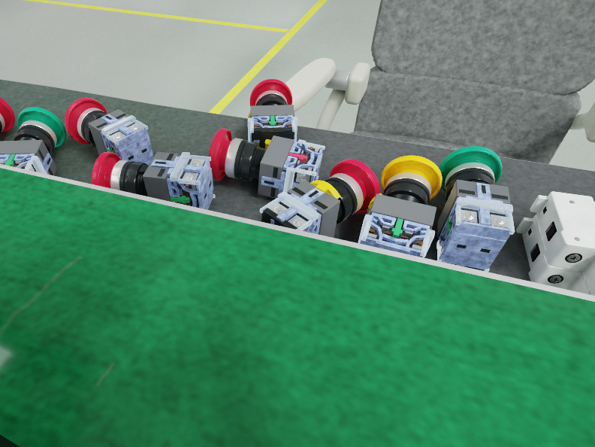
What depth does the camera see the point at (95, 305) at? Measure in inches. Roughly 6.0 in from the viewpoint.
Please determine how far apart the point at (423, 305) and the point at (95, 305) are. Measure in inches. 5.1 in
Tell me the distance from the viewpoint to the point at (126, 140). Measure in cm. The camera is 29.6 cm from the point at (126, 140).
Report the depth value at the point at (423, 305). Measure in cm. Roughly 16.4 cm.
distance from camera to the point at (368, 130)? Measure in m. Maybe 0.914 m.
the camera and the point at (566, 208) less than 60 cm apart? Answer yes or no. Yes
